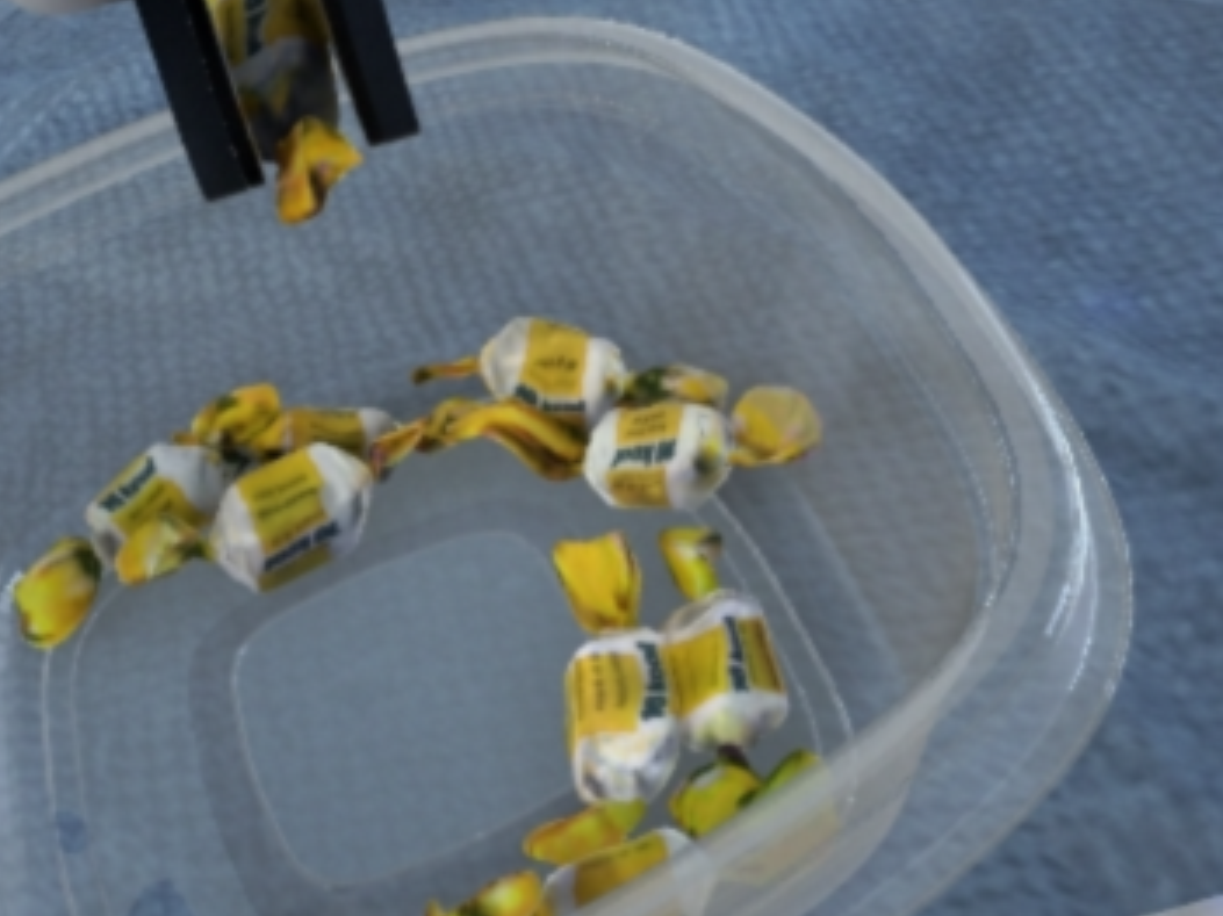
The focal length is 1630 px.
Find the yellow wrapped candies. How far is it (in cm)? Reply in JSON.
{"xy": [510, 360], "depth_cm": 28.0}
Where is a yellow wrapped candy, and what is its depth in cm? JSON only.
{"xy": [674, 444], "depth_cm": 25.6}
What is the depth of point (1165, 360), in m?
0.268
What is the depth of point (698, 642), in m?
0.231
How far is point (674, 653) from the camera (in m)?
0.233
